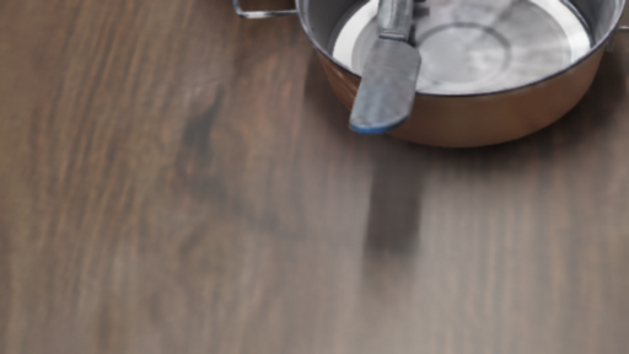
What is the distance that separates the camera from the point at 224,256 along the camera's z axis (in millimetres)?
378

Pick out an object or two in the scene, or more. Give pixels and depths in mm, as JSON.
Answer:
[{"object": "grey knife", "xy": [383, 86], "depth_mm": 366}]

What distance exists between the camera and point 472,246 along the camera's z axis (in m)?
0.37

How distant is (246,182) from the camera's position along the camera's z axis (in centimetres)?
39.8

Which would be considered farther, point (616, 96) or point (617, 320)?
point (616, 96)

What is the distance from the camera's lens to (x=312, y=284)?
368 millimetres

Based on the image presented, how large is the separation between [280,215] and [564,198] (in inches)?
3.21

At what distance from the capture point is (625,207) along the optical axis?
1.237 ft

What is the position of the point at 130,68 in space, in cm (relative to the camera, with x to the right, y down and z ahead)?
(-6.0, -3.6, 43.9)

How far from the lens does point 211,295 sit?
369mm

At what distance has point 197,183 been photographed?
0.40 meters

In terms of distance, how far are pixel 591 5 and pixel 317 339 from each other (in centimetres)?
14.8

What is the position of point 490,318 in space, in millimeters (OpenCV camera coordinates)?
(47, 38, 354)

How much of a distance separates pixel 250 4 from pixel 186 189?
0.288 feet

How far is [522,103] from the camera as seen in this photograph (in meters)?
0.38

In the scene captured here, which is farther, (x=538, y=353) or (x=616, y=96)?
(x=616, y=96)

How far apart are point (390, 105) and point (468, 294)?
0.182ft

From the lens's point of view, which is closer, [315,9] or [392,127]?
[392,127]
